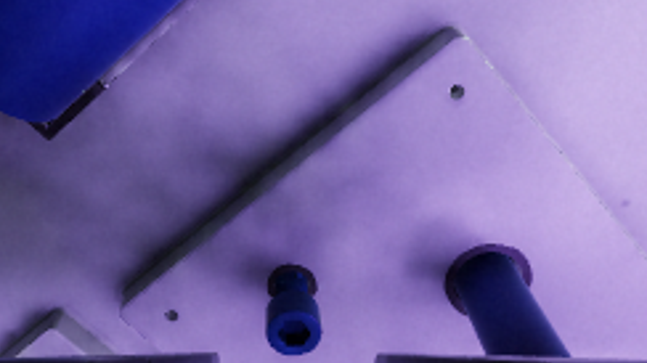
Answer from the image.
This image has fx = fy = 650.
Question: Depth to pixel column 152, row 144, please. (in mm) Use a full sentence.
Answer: Measured from the camera, pixel column 152, row 144 is 156 mm away.

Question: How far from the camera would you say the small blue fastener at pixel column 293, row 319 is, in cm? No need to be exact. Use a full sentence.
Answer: In this image, the depth of the small blue fastener at pixel column 293, row 319 is roughly 15 cm.

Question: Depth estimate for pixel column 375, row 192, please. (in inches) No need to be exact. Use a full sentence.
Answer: Looking through the camera, pixel column 375, row 192 is about 6 in away.

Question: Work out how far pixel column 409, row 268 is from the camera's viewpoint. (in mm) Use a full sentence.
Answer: The estimated depth of pixel column 409, row 268 from the camera is 166 mm.

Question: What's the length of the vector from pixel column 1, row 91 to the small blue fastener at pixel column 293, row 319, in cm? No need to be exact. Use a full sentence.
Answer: From pixel column 1, row 91 to the small blue fastener at pixel column 293, row 319 it is 8 cm.

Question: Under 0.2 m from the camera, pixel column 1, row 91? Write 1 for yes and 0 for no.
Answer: 1

